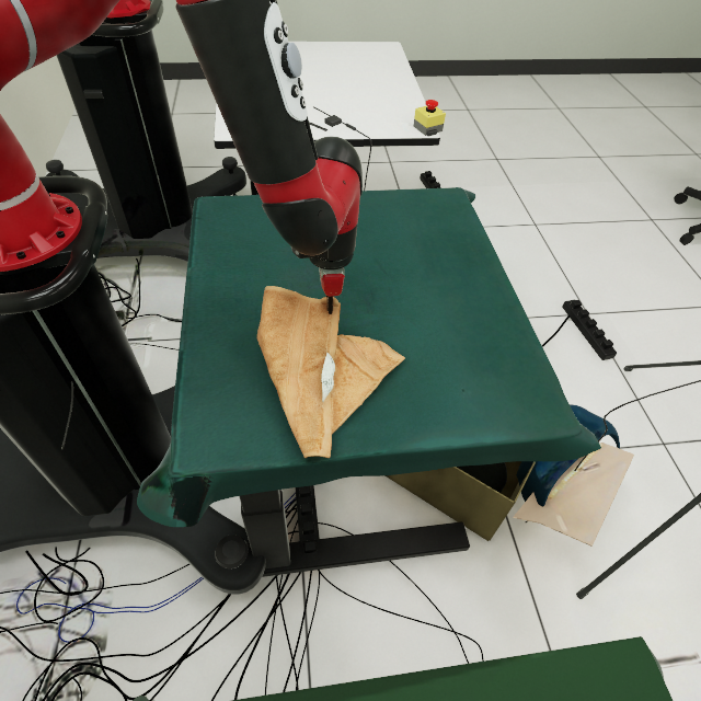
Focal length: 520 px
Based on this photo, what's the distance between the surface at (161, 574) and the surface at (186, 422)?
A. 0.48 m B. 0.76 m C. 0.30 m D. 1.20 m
B.

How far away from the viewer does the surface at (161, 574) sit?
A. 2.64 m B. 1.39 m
B.

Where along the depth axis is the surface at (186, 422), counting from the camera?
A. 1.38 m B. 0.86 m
B.

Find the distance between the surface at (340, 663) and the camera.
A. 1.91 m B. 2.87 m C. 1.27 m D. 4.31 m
C.

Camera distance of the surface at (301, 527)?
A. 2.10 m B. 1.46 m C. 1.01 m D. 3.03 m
B.

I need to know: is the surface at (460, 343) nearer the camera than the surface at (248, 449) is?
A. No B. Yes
A.

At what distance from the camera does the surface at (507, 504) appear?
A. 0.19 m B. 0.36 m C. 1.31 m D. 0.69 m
C.

